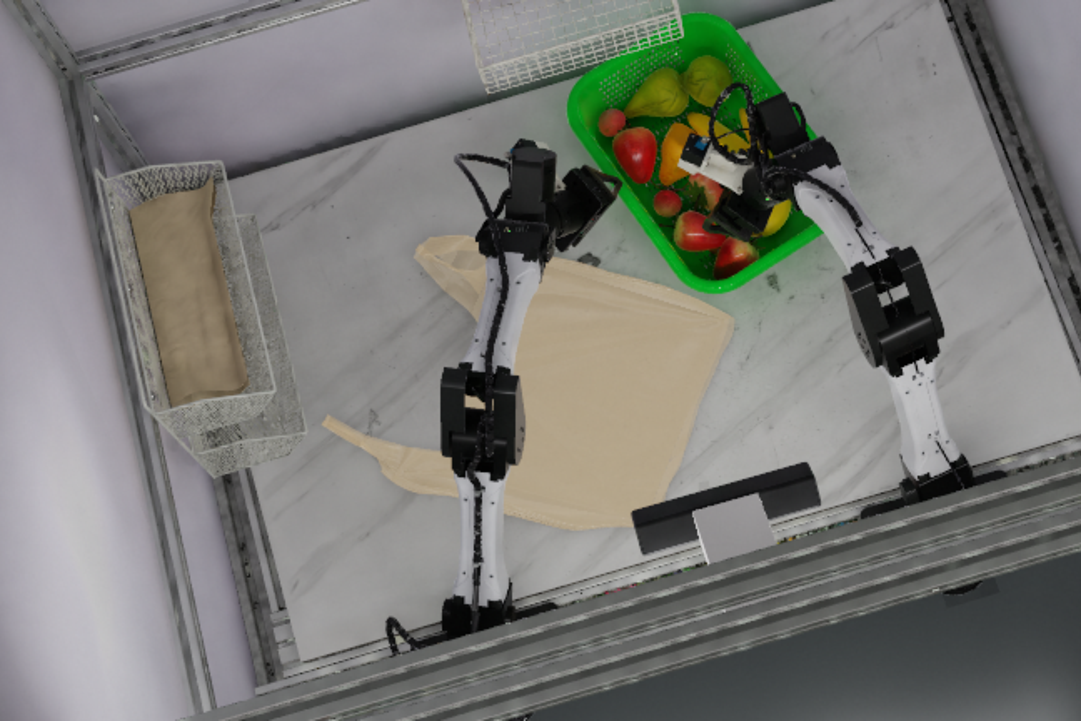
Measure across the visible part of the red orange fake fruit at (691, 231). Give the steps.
Real size ≈ 7.0 cm
Opposite edges: (675, 215), (710, 250)
Size in pixels = √((710 − 675)² + (250 − 215)²) = 49 px
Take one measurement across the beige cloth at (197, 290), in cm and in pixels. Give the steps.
Real size ≈ 10.1 cm
Opposite edges: (148, 301), (226, 285)
Size in pixels = √((226 − 148)² + (301 − 285)²) = 80 px
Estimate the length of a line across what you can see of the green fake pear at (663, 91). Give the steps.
Real size ≈ 7.4 cm
Opposite edges: (635, 93), (687, 91)
Size in pixels = √((687 − 635)² + (93 − 91)²) = 52 px
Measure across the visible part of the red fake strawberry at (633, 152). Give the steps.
Real size ≈ 6.7 cm
Opposite edges: (626, 173), (643, 128)
Size in pixels = √((643 − 626)² + (173 − 128)²) = 48 px
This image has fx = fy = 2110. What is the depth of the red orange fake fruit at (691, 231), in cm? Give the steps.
Distance from the camera = focal length × real size / size in pixels = 2110 × 7.0 / 49 = 301.4 cm
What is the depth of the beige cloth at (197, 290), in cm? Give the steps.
Distance from the camera = focal length × real size / size in pixels = 2110 × 10.1 / 80 = 266.4 cm
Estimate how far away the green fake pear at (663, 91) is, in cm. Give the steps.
Distance from the camera = focal length × real size / size in pixels = 2110 × 7.4 / 52 = 300.3 cm
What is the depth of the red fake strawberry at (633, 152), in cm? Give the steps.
Distance from the camera = focal length × real size / size in pixels = 2110 × 6.7 / 48 = 294.5 cm
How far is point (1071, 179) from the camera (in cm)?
286.1
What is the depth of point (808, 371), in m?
2.850
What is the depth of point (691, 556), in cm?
279.2
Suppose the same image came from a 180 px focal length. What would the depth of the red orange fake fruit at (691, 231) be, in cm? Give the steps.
Distance from the camera = focal length × real size / size in pixels = 180 × 7.0 / 49 = 25.7 cm
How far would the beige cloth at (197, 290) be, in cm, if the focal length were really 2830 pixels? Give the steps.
Distance from the camera = focal length × real size / size in pixels = 2830 × 10.1 / 80 = 357.3 cm
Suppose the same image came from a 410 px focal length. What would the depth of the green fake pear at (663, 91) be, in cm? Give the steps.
Distance from the camera = focal length × real size / size in pixels = 410 × 7.4 / 52 = 58.3 cm
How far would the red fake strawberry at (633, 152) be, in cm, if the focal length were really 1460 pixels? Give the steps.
Distance from the camera = focal length × real size / size in pixels = 1460 × 6.7 / 48 = 203.8 cm
